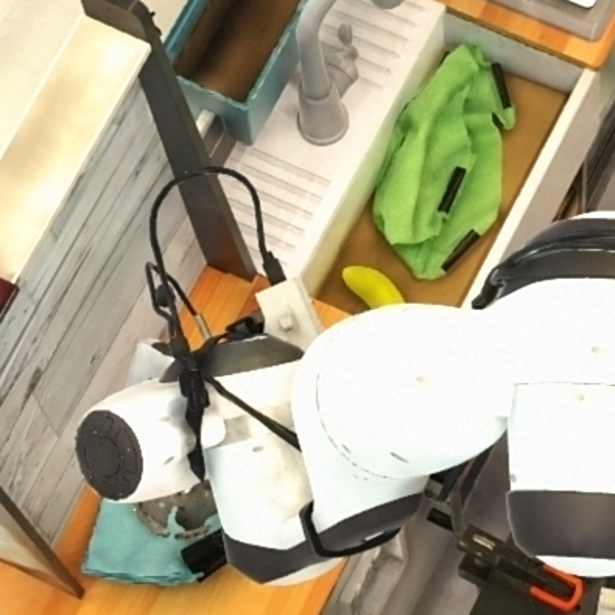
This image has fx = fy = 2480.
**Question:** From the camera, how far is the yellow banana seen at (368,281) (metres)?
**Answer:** Along the camera's viewing axis, the yellow banana seen at (368,281) is 2.37 m out.

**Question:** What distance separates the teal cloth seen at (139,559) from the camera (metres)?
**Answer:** From the viewpoint of this photo, the teal cloth seen at (139,559) is 2.21 m away.

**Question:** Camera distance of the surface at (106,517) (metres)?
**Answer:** Seen from the camera, the surface at (106,517) lies at a depth of 2.23 m.

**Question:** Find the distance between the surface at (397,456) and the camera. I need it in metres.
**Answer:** The camera depth at the surface at (397,456) is 1.51 m.

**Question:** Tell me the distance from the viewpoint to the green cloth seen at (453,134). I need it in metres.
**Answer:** The depth of the green cloth seen at (453,134) is 2.43 m.

